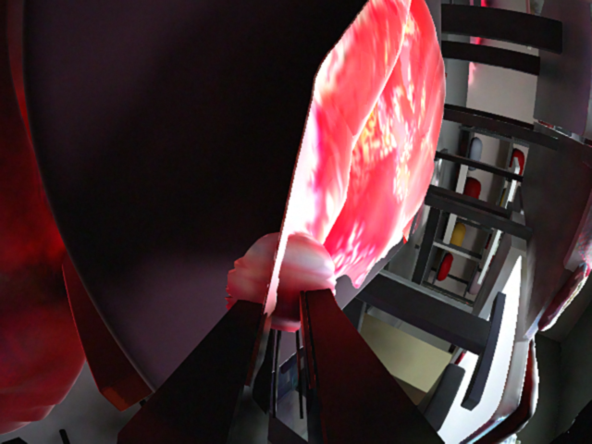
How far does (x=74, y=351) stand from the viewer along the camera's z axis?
0.25 metres

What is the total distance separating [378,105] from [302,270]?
0.12m

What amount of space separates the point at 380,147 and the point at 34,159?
15.98 inches

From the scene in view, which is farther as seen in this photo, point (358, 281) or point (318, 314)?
point (358, 281)

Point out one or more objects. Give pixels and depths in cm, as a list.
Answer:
- red fabric (361, 149): 15.4 cm

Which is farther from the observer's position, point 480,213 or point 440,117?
point 480,213

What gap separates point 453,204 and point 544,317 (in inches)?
21.62

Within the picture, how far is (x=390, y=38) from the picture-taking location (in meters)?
0.10

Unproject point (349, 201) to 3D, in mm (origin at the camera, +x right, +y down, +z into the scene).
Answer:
(31, -12, 158)

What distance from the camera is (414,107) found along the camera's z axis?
18.7cm

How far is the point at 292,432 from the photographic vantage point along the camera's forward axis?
0.37 metres

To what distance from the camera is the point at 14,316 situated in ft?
0.54

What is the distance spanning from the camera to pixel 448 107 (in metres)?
1.32

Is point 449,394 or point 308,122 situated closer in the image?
point 308,122

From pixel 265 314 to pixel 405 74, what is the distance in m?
0.18

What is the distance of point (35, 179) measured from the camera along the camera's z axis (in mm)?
224

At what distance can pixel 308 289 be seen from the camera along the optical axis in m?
0.08

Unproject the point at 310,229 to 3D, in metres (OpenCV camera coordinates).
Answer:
(0.004, 0.002, 0.081)
